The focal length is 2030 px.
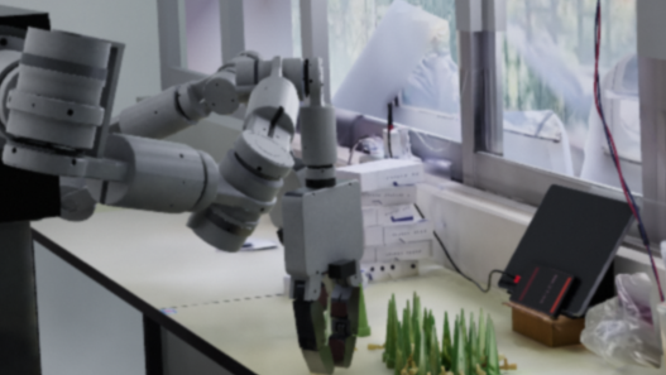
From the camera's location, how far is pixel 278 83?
2926 millimetres

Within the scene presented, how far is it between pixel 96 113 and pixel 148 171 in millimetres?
132

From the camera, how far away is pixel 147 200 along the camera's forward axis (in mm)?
2595

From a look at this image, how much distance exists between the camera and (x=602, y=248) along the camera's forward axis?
322.0cm

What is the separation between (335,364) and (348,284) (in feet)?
0.407

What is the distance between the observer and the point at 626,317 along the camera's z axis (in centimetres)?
307.7

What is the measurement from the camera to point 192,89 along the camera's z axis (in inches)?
130.86

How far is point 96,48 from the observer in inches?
97.01

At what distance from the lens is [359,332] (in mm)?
3374

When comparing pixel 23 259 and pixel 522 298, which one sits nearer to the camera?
pixel 23 259

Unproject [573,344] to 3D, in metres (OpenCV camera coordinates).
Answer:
(0.385, 0.251, 3.261)

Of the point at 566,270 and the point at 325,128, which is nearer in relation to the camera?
the point at 325,128

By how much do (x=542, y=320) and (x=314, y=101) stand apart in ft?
1.816

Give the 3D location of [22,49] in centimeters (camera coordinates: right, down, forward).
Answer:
(-41.3, -18.3, 270.1)

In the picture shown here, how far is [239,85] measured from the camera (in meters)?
3.026

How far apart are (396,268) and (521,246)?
440mm

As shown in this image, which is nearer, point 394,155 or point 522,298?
point 522,298
